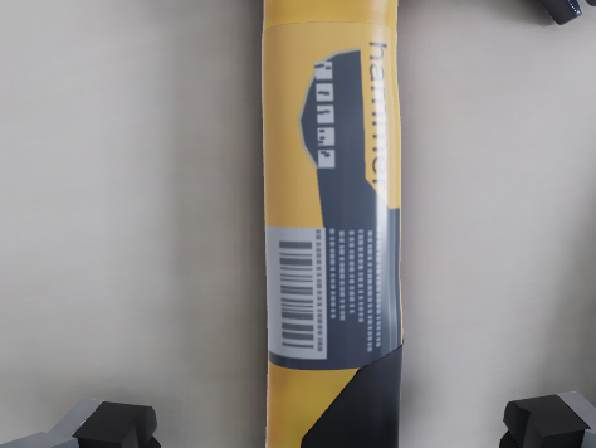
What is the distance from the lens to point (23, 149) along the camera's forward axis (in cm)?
10.0

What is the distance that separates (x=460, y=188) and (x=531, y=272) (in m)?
0.026

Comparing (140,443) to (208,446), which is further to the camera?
(208,446)

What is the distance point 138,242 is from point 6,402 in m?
0.063

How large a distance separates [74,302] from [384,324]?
2.78 inches

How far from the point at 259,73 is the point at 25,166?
0.058 meters

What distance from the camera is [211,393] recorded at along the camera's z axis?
10.6 centimetres

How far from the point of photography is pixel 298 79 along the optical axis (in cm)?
7.6

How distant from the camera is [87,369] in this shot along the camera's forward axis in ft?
0.349

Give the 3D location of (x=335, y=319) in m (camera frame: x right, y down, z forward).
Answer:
(0.006, 0.016, 0.081)

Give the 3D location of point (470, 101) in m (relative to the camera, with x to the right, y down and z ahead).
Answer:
(0.036, -0.026, 0.095)

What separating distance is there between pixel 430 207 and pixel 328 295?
3.3cm

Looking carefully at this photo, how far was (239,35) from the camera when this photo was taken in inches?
3.75

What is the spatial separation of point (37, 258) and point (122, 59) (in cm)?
5.0

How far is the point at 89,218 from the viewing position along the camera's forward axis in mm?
101

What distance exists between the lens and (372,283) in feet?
0.264

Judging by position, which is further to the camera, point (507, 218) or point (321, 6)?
point (507, 218)

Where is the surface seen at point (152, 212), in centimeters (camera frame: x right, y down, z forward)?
(-3.1, -0.3, 10.1)

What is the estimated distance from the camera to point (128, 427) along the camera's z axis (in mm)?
76

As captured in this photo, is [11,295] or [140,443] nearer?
[140,443]

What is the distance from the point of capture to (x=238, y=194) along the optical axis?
100mm
